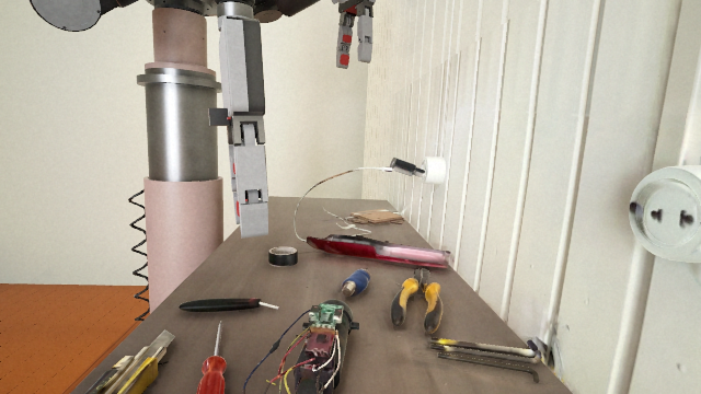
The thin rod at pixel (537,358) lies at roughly 13.5 inches from the camera.
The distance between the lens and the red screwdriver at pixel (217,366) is 11.7 inches.
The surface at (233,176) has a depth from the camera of 21.3 inches.
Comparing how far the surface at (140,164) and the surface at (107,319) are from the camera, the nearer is the surface at (107,319).
